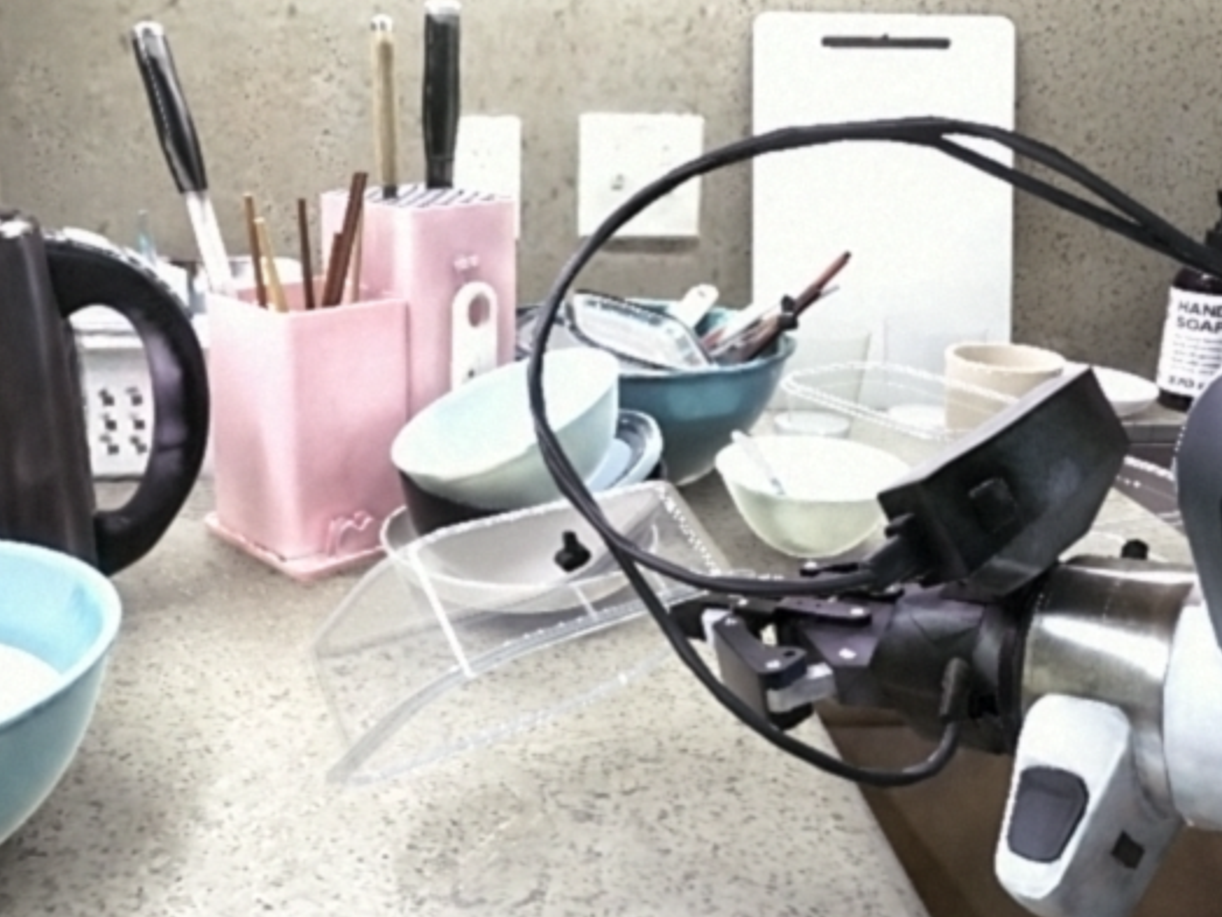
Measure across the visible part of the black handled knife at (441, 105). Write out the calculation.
Physical size ≈ 13.1 cm
Edges: (441, 0), (441, 188)
Size in the image = 188 - 0 = 188 px
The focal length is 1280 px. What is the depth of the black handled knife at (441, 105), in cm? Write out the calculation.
Distance = focal length × physical size / size in the image = 1280 × 13.1 / 188 = 89.2 cm
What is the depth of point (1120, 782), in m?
0.42
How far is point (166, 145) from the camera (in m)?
0.84
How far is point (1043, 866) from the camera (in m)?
0.42
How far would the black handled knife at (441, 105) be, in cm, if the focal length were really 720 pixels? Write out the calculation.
Distance = focal length × physical size / size in the image = 720 × 13.1 / 188 = 50.2 cm
